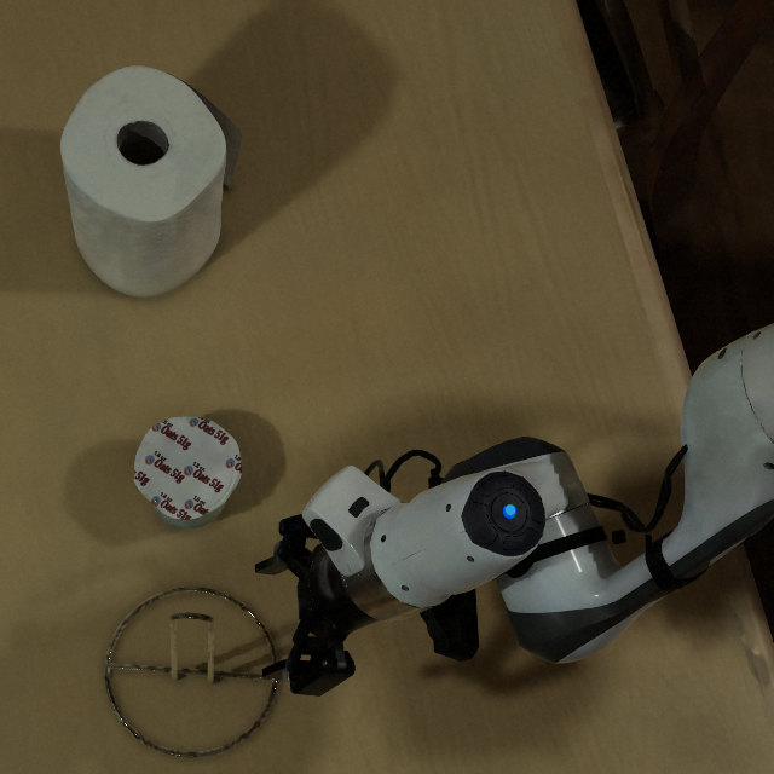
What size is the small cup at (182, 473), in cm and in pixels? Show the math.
Real span ~ 10.2 cm
Opposite edges: (159, 516), (212, 422)
Span in pixels = sqrt((212 - 159)**2 + (516 - 422)**2) = 108 px
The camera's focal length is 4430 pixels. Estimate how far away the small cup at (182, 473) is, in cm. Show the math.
Depth = focal length * real span / span in pixels = 4430 * 10.2 / 108 = 418.4 cm
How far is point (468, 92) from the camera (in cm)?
414.1
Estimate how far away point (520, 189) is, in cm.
411.6
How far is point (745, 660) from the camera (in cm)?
400.0
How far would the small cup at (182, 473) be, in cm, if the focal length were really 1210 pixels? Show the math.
Depth = focal length * real span / span in pixels = 1210 * 10.2 / 108 = 114.3 cm
